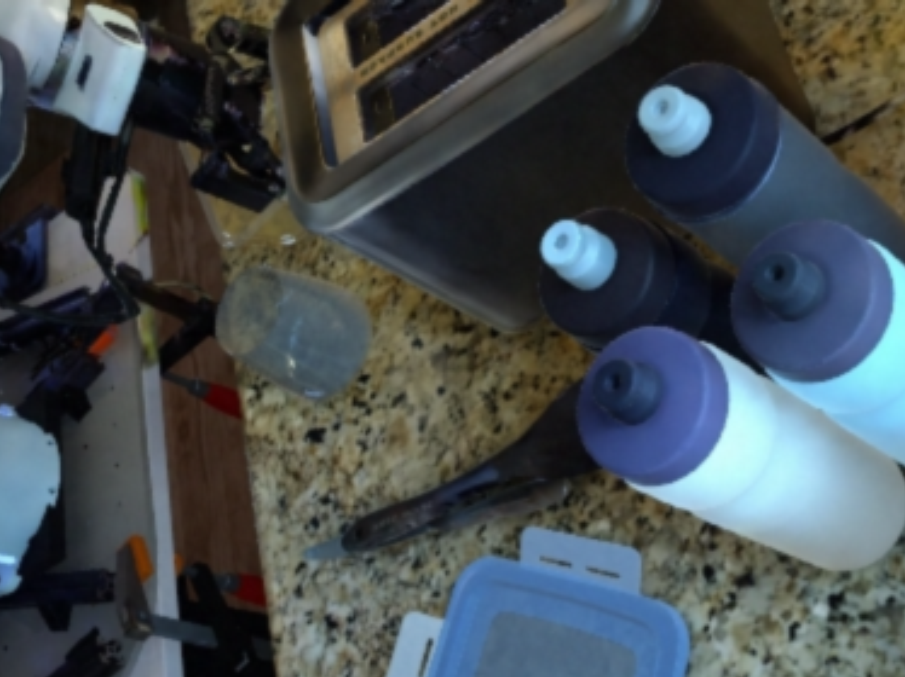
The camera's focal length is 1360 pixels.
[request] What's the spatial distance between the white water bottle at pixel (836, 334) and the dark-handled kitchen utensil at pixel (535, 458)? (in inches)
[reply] about 14.1 in
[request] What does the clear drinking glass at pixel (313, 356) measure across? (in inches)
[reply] about 4.3 in
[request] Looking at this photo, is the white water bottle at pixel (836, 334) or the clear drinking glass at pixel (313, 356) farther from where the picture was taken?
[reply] the clear drinking glass
